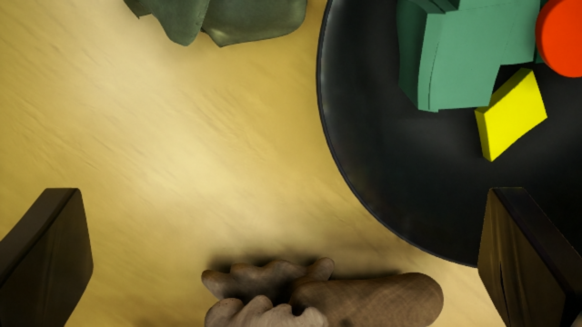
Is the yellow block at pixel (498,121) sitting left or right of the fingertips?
Right.
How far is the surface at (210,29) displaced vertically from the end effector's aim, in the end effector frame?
Up by 1.2cm.
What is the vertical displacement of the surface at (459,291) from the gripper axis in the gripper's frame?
Down by 13.5cm.
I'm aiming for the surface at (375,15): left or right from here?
Right.
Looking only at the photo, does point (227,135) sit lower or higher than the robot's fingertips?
Higher.
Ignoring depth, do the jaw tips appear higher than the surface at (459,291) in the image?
Yes.
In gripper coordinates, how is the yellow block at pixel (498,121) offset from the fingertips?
Right by 9.4cm, down by 2.6cm, forward by 12.3cm.
